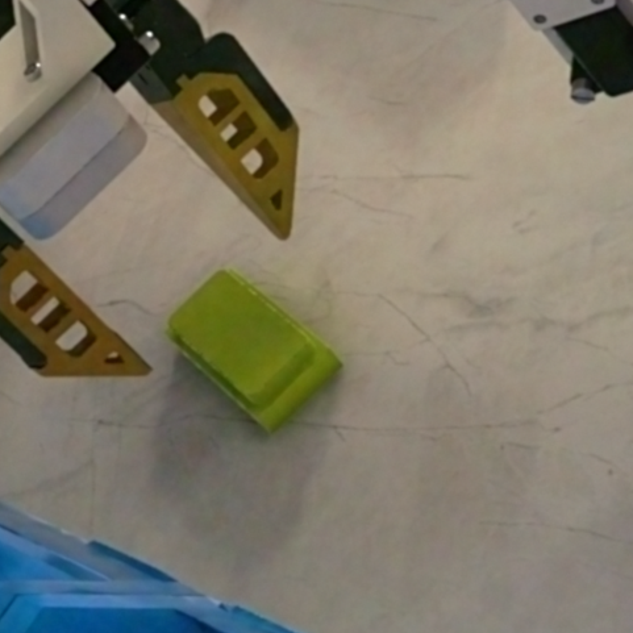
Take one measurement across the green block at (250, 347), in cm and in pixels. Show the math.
Physical span ≈ 3.2 cm
Opposite edges: (217, 384), (284, 310)
Span in pixels = √((284 - 217)² + (384 - 310)²) = 100 px
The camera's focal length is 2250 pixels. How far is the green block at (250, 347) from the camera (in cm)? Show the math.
Depth = focal length · physical span / span in pixels = 2250 · 3.2 / 100 = 72.0 cm
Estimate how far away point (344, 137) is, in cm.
78.1
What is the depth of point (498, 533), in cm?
62.9
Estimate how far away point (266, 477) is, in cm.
69.5
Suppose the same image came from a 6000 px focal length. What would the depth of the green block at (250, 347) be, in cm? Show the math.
Depth = focal length · physical span / span in pixels = 6000 · 3.2 / 100 = 192.0 cm
